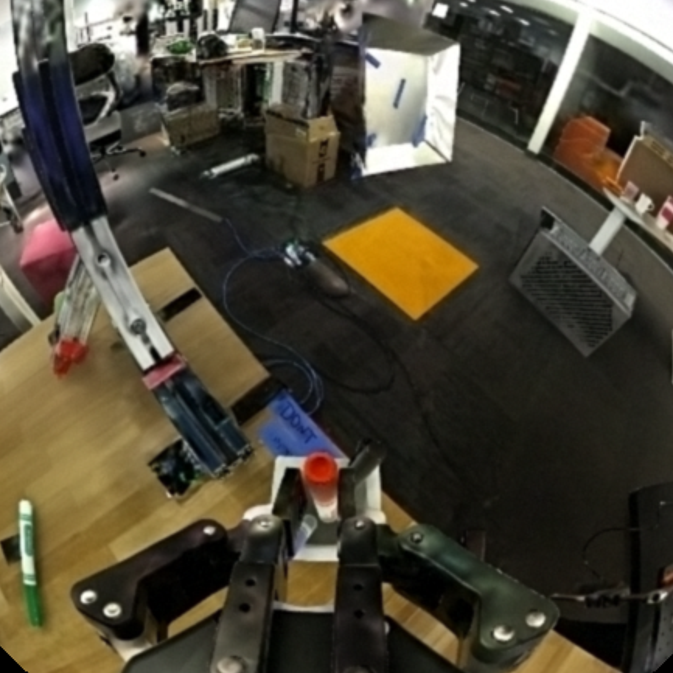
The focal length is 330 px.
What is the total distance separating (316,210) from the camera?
1.741m

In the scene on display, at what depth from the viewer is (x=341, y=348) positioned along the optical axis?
4.132 ft

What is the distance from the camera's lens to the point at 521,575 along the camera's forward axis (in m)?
0.810

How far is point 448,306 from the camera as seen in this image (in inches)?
57.22

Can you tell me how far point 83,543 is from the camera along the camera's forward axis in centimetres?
20.3

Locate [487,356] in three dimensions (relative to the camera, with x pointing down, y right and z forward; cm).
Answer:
(9.4, 65.7, 132.2)

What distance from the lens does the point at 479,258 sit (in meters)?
1.696

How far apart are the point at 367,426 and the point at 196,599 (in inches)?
41.45

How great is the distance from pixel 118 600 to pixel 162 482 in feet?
0.784

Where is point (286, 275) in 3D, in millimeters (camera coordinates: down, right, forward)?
(-271, -224, 1435)

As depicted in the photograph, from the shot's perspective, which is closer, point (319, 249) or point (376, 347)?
point (376, 347)

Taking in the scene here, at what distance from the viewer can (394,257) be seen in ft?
5.232

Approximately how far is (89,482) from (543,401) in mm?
1522

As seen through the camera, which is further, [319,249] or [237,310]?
[319,249]

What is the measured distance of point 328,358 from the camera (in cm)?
123.0

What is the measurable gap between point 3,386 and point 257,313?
106.0 cm

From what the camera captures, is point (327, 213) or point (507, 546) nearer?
point (507, 546)
